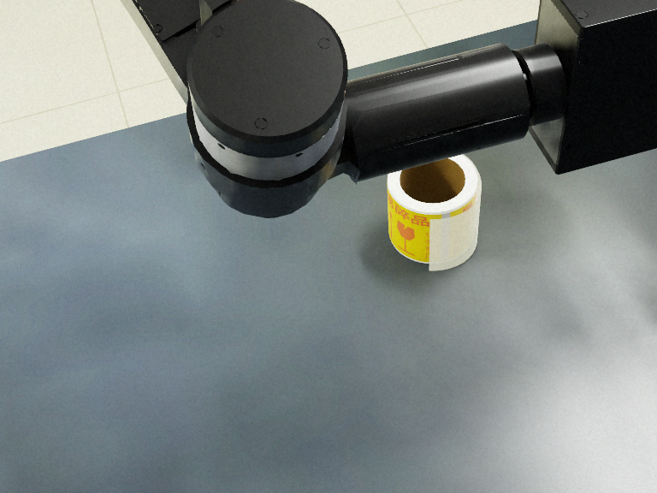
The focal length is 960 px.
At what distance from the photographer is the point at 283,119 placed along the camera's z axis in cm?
34.9

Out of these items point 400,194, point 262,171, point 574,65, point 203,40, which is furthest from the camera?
point 400,194

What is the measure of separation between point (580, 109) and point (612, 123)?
24 mm

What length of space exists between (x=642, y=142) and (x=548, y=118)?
0.205 ft

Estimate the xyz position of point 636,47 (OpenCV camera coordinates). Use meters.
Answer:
(0.139, -0.090, 0.434)

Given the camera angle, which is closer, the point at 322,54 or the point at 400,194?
the point at 322,54

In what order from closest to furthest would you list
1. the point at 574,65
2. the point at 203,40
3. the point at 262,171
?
the point at 203,40 < the point at 262,171 < the point at 574,65

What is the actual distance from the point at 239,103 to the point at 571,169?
207 mm

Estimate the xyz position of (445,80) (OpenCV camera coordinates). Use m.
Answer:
(0.053, -0.075, 0.434)

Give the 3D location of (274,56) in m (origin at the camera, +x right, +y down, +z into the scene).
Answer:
(-0.020, -0.070, 0.355)

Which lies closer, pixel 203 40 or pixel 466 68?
pixel 203 40

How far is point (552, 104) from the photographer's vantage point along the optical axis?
1.471ft

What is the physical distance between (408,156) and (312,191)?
0.053m

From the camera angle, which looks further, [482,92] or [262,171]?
[482,92]

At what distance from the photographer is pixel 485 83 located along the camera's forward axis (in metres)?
0.435

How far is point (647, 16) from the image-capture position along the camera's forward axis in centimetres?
42.1

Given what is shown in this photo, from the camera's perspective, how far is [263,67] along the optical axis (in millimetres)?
354

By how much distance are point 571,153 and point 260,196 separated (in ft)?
0.557

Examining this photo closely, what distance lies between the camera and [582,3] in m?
0.426

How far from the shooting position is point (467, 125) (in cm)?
43.8

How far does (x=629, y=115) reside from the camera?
0.468m

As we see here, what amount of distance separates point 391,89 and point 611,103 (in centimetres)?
10.9

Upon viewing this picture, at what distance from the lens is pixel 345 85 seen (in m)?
0.356
